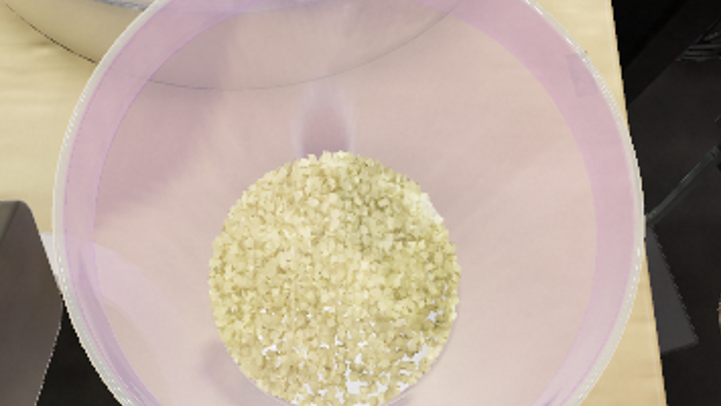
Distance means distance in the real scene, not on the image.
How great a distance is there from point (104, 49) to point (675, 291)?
2.827ft

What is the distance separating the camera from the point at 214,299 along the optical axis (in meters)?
0.17

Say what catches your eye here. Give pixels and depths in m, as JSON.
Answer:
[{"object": "millet", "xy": [399, 287], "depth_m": 0.176}, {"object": "pink cup", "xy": [169, 120], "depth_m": 0.131}]

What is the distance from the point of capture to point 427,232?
0.18m

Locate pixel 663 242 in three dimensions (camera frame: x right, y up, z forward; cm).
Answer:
(36.8, -4.7, 101.0)

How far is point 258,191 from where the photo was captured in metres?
0.17

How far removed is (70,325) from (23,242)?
2.999ft

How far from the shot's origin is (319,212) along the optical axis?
0.18m

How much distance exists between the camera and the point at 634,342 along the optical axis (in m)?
0.18

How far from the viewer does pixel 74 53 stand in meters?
0.19

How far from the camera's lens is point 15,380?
0.303ft

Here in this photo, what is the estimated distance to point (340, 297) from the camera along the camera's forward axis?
0.574ft

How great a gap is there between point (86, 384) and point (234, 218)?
83.4 cm

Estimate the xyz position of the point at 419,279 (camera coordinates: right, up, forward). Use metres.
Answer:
(0.012, -0.016, 0.176)
